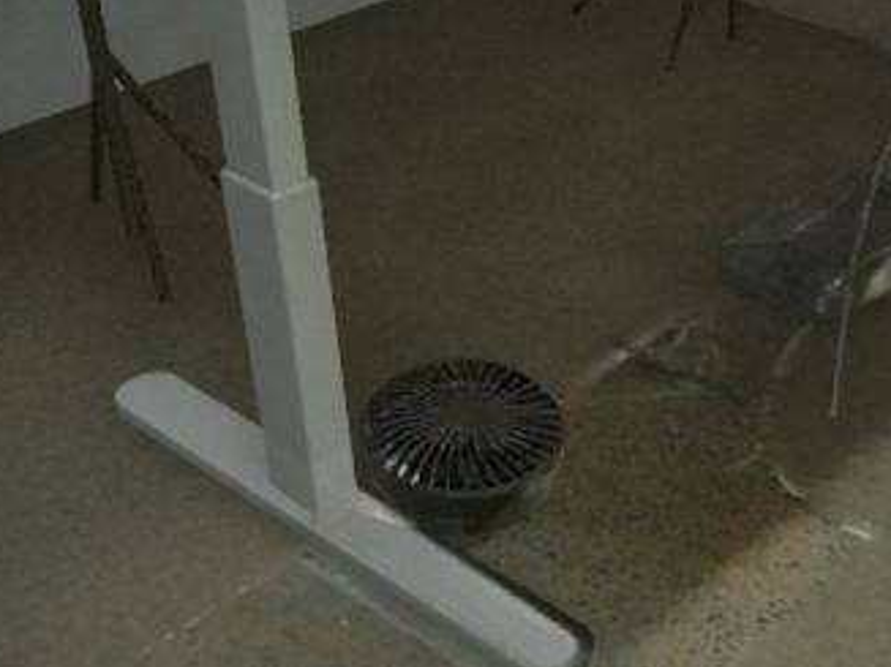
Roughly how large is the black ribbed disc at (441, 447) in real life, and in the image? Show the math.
True size ≈ 20.0 cm
Endpoints: (360, 447), (563, 447)
Size in the image = 563 - 360 = 203 px
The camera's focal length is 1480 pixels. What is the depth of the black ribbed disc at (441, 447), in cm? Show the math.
Depth = focal length * true size / size in the image = 1480 * 20.0 / 203 = 145.8 cm
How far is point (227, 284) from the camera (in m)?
1.874
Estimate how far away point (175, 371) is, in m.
1.709
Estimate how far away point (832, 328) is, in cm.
179.8
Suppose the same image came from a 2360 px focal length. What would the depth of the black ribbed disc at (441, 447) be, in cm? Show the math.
Depth = focal length * true size / size in the image = 2360 * 20.0 / 203 = 232.5 cm
